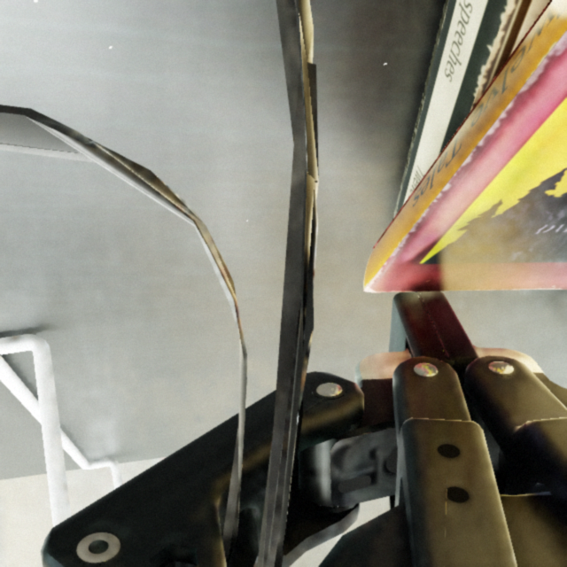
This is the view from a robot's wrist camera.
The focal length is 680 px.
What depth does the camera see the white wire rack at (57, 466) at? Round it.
18 centimetres
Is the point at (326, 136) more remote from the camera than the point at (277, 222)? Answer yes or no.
no
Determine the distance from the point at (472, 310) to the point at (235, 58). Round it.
19 centimetres
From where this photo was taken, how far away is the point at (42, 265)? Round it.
17 centimetres
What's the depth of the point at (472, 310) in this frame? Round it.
28 centimetres
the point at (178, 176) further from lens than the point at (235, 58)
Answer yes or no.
yes
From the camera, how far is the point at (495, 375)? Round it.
12 centimetres
